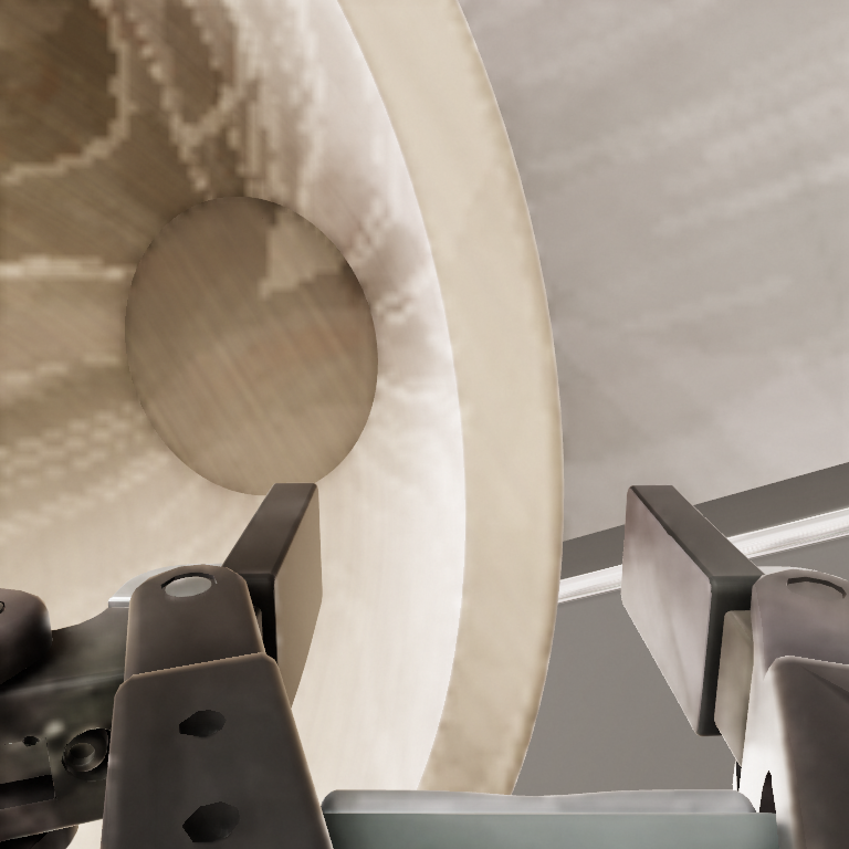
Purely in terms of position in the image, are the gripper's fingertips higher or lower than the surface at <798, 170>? In the image, the gripper's fingertips appear lower than the surface at <798, 170>.
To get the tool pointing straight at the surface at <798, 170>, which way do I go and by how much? Just 100 millimeters right and 69 millimeters up.
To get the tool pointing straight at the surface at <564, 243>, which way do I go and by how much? Just 39 millimeters right and 49 millimeters up.
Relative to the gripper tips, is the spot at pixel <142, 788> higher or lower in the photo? In the photo, the spot at pixel <142, 788> appears lower than the gripper tips.
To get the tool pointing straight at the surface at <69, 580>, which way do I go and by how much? Just 144 millimeters left and 76 millimeters down.
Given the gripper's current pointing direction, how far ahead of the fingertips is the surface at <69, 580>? 143 millimeters along the approach axis.
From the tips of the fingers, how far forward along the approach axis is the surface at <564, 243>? Around 137 millimeters to go.
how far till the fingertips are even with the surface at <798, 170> 108 millimeters ahead.
